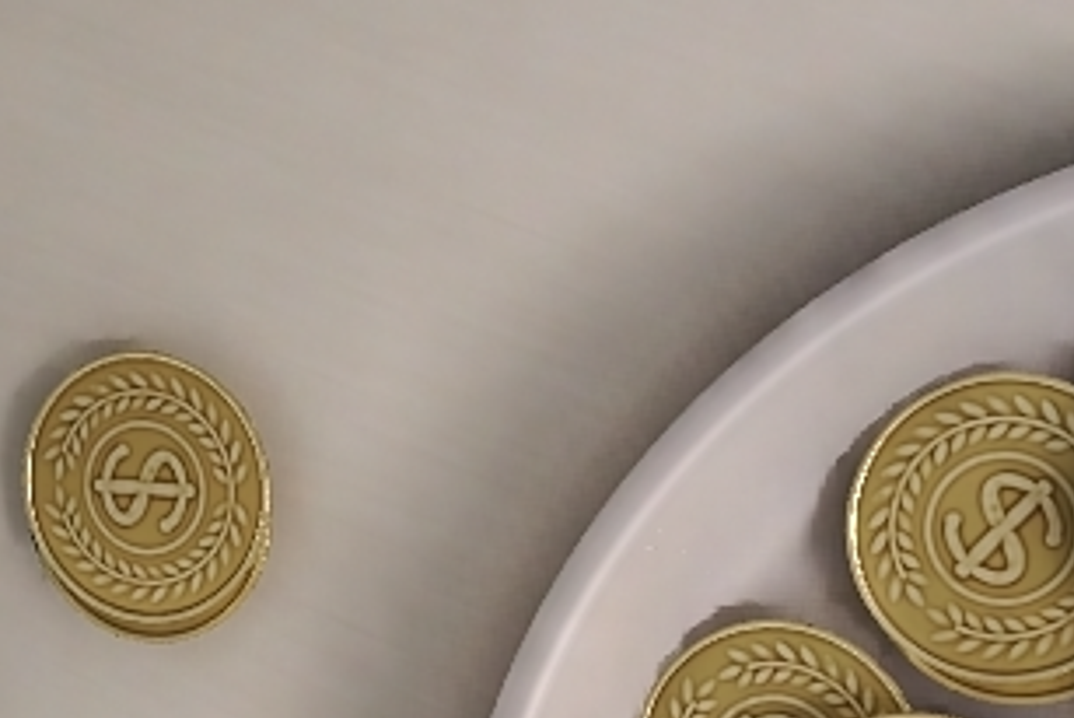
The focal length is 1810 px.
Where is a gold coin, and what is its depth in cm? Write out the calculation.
Position in the image: (159, 478)
Edge pixels: (85, 364), (208, 609)
Apparent span = √((208 - 85)² + (609 - 364)²) = 274 px
True span ≈ 3.4 cm
Distance from the camera = focal length × true span / apparent span = 1810 × 3.4 / 274 = 22.5 cm
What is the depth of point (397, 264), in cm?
21.8
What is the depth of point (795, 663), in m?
0.21
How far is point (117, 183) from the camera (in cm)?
22.7
